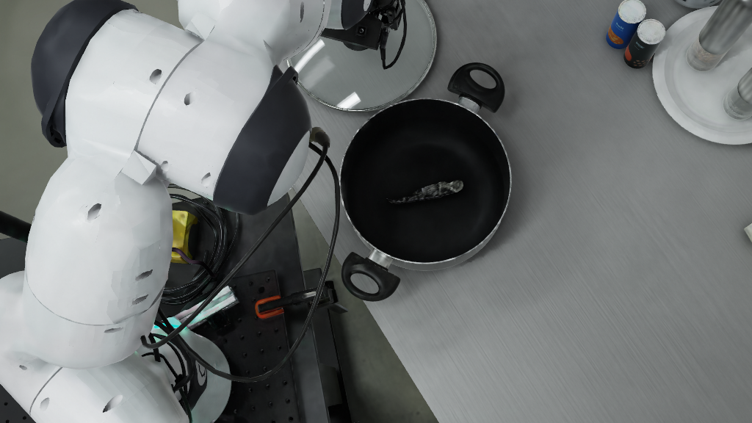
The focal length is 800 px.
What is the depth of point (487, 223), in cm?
119.7
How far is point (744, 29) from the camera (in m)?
1.099
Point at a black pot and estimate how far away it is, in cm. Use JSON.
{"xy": [468, 219], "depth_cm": 120.8}
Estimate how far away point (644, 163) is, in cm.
121.3
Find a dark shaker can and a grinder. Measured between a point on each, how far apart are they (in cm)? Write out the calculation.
Dark shaker can: pixel (637, 59), depth: about 121.9 cm
Grinder: pixel (700, 62), depth: about 121.2 cm
Offset in the image plane: about 9.4 cm
Depth offset = 121.9 - 121.2 = 0.7 cm
Distance = sqrt(offset in the image plane^2 + depth offset^2) = sqrt(9.4^2 + 0.7^2) = 9.4 cm
